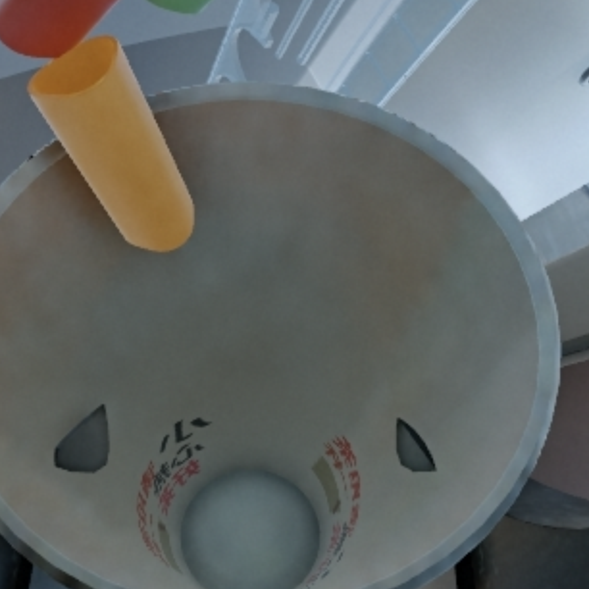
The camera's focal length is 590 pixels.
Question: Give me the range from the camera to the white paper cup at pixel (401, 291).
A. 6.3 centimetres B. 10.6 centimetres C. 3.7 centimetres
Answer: B. 10.6 centimetres

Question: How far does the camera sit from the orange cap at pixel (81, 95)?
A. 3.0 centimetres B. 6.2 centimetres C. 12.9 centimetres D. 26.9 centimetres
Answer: B. 6.2 centimetres

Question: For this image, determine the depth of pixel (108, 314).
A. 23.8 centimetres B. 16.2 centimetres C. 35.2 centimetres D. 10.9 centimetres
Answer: D. 10.9 centimetres

